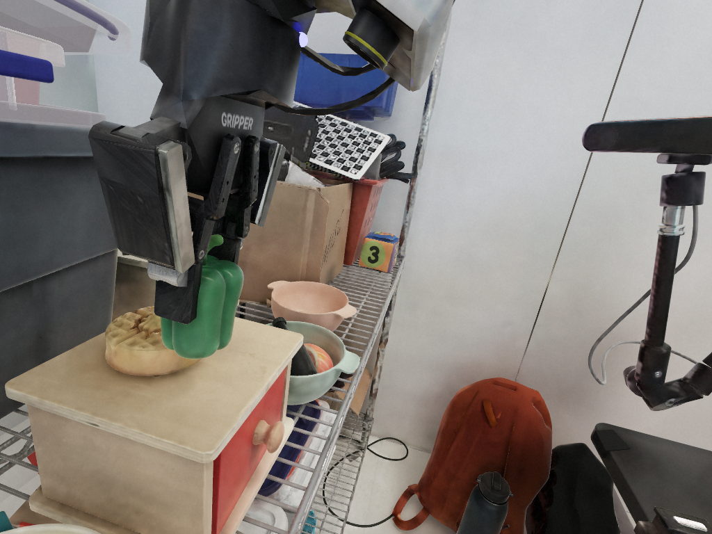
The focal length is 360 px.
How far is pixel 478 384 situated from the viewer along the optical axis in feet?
3.345

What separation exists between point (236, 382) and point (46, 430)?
4.87 inches

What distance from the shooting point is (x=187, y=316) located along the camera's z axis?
0.199 meters

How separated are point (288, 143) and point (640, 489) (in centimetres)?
69.4

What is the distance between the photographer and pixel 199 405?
235 mm

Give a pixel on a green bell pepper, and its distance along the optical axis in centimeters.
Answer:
(192, 343), 21.2 centimeters

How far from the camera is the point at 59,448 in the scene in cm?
24.3

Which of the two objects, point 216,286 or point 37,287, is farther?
point 37,287

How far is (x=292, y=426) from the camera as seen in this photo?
36.4 cm

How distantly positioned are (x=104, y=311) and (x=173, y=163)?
1.107ft

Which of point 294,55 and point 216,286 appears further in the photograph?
point 216,286

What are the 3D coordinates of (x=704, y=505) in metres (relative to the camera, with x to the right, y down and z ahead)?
(0.300, 0.206, 0.310)

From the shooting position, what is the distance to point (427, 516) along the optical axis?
1051 millimetres

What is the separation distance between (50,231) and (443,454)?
100.9cm

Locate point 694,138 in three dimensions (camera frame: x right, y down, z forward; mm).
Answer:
(281, -106, 298)

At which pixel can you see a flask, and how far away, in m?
(483, 514), 0.870 m

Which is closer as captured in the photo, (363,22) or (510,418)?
(363,22)

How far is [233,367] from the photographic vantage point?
10.92 inches

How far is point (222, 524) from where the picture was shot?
0.846 feet
